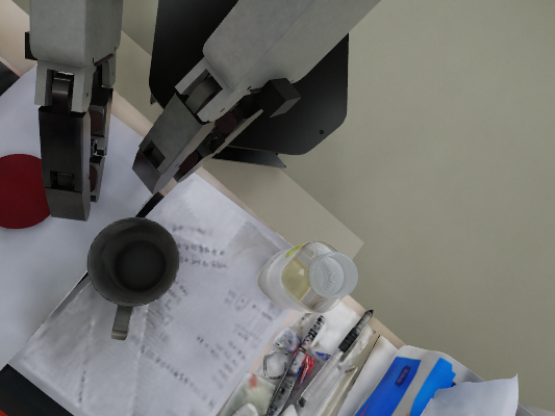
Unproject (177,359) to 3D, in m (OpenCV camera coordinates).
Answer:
(-0.116, 0.175, 0.500)

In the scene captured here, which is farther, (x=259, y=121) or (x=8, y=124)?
(x=259, y=121)

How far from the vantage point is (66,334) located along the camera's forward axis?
47.3 centimetres

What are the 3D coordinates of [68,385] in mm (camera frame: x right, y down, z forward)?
(-227, 192, 464)

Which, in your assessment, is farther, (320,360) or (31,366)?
(320,360)

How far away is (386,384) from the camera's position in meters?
0.514

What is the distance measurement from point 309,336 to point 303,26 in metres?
0.364

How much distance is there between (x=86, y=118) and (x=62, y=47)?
0.216ft

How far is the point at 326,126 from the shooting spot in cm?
115.4

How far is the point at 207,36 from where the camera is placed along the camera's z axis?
43.93 inches

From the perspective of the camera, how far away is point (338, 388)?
1.729 feet

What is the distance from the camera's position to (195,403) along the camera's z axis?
495mm

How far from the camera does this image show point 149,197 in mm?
517

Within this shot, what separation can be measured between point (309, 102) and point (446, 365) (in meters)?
0.829

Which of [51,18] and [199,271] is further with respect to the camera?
[199,271]

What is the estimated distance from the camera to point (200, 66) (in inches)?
13.25

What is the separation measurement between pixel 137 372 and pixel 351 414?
262mm

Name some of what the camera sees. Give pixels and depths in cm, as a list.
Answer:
- black pen (338,353): 53.8 cm
- grey cup (142,249): 50.7 cm
- clear water bottle (279,275): 43.2 cm
